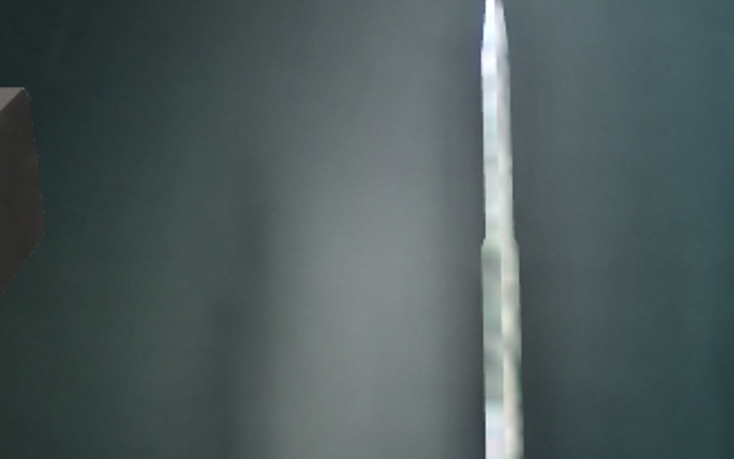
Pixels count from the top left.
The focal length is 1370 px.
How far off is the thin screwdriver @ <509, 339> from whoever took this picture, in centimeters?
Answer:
Roughly 18.4 cm.
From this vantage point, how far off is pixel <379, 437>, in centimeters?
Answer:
The depth is 18.9 cm.
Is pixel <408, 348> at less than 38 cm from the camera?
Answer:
yep
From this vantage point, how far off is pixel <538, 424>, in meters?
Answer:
It's roughly 0.188 m from the lens.
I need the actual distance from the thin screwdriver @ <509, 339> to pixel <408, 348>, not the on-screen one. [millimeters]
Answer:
It's about 15 mm.
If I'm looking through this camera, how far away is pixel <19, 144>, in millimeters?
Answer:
Roughly 97 mm.
